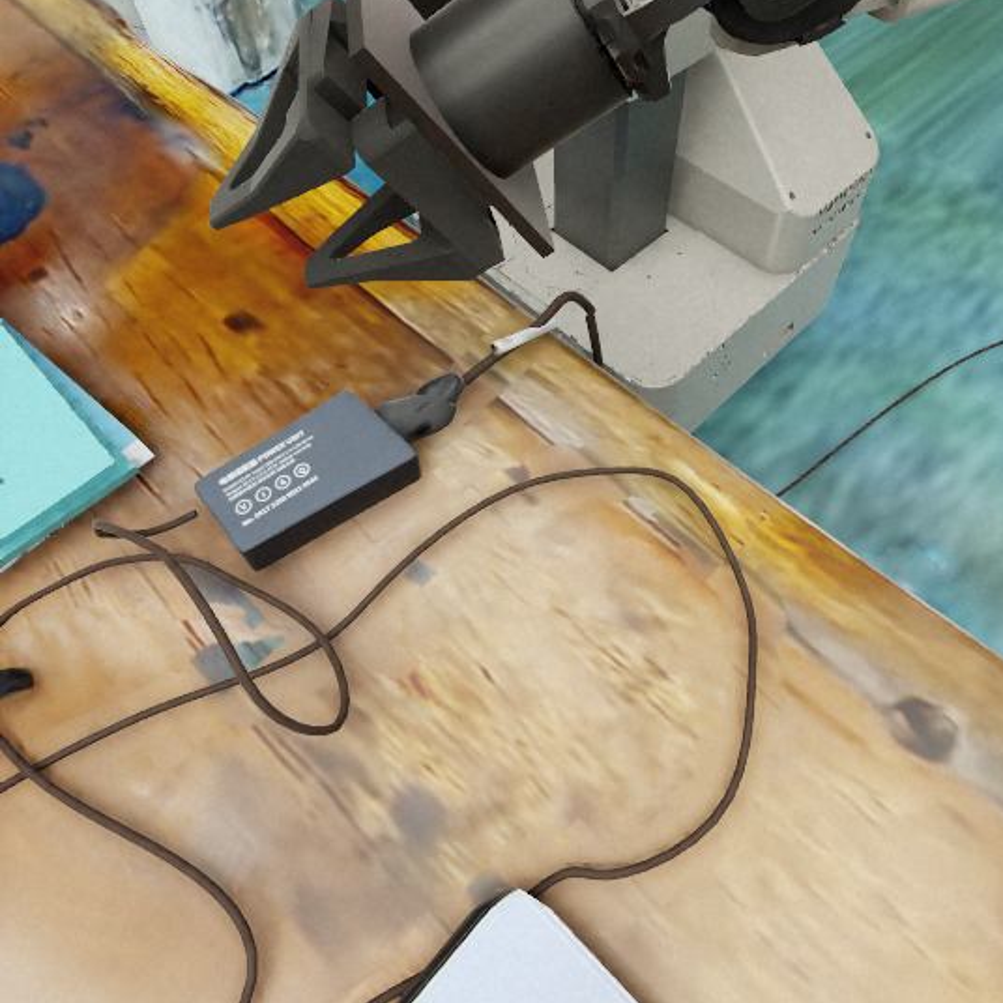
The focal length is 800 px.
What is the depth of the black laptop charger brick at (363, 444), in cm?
38.4
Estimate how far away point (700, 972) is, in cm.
30.1
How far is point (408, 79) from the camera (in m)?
0.247
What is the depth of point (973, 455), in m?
1.262
